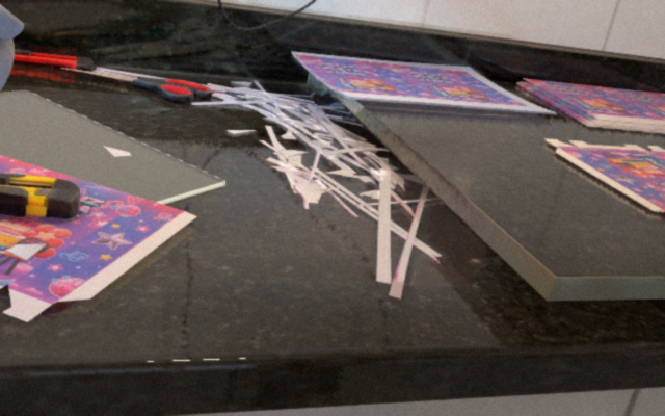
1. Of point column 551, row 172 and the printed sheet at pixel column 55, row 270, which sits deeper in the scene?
Point column 551, row 172.
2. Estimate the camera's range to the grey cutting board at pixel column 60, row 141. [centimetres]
Around 72.8 cm.
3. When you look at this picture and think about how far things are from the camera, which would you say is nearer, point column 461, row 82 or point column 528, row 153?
Point column 528, row 153.
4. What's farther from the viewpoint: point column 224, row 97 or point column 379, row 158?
Point column 224, row 97.
